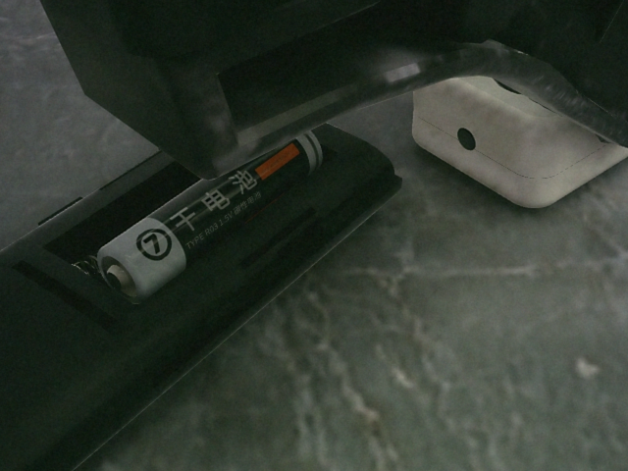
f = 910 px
Tell me the distance from the camera to the surface at (x=144, y=393). I need it in inches. A rough figure will do.
Answer:
5 inches
Camera-to-surface at (x=478, y=98) range, in inches? A rough figure will do.
Answer:
6 inches
How far away from the viewer does the surface at (x=240, y=468) sit, in inches? A rough figure will do.
Answer:
5 inches
Please report the distance between the lens and the surface at (x=252, y=210). I need it in inches. A rough figure will do.
Answer:
6 inches
